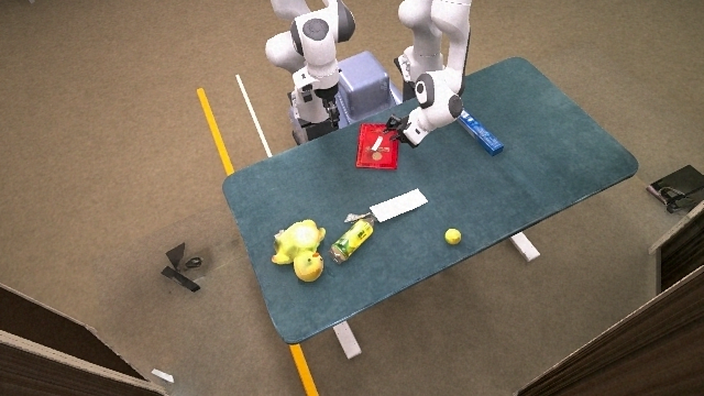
distance from camera to the yellow plush toy at (306,233)?
(A) 3.35 metres
(B) 5.13 metres
(C) 1.42 metres
(D) 2.18 metres
(C) 1.42 metres
For this image, determine the depth of the white bookmark at (413,198).
(A) 6.41 metres
(B) 3.16 metres
(C) 1.56 metres
(C) 1.56 metres
Checking: how far is the long blue carton box at (487,141) from my camera right now?
(A) 0.81 metres
(B) 0.40 metres
(C) 1.63 metres
(D) 0.20 metres
(C) 1.63 metres
Distance between the long blue carton box at (487,141) and the white bookmark at (413,198) please
(A) 0.37 metres
(B) 0.18 metres
(C) 0.75 metres
(A) 0.37 metres
Depth reading at point (460,186)?
(A) 1.59 metres
(B) 0.80 metres
(A) 1.59 metres
How far away does point (518,120) sit from the point where this was shot?
(A) 3.05 metres
(B) 1.73 metres
(C) 0.98 metres
(B) 1.73 metres
depth of point (565,207)
(A) 1.05 metres
(B) 1.51 metres
(C) 0.73 metres
(B) 1.51 metres
From where this photo was taken, how far away is point (293,167)?
(A) 1.69 metres
(B) 3.51 metres
(C) 2.44 metres
(D) 5.05 metres
(A) 1.69 metres
